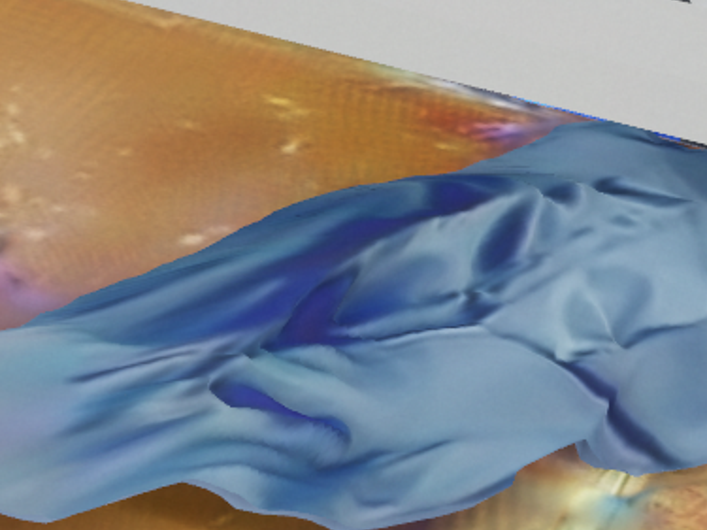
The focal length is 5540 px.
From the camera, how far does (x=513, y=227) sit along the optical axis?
455.1 cm

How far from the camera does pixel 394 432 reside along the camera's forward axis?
4.444 meters

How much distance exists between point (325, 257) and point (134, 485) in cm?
26.3

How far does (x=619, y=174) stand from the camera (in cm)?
462.4

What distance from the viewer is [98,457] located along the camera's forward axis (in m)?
4.410

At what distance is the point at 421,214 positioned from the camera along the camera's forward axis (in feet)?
14.944

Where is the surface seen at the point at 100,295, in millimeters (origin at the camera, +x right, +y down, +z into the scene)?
(-210, 25, 4607)

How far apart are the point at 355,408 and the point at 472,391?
96mm

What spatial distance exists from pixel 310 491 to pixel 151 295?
270 mm

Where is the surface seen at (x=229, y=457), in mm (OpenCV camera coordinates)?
(-98, 152, 4377)

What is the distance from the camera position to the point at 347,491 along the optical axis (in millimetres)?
4386

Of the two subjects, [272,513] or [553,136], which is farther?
[553,136]

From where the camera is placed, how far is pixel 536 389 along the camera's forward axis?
4444 millimetres

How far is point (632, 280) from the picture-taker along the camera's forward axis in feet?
14.827

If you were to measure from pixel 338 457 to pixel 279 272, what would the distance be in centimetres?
17.8

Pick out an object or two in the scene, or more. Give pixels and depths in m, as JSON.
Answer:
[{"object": "crumpled blue garment", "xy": [193, 372], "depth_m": 4.447}]
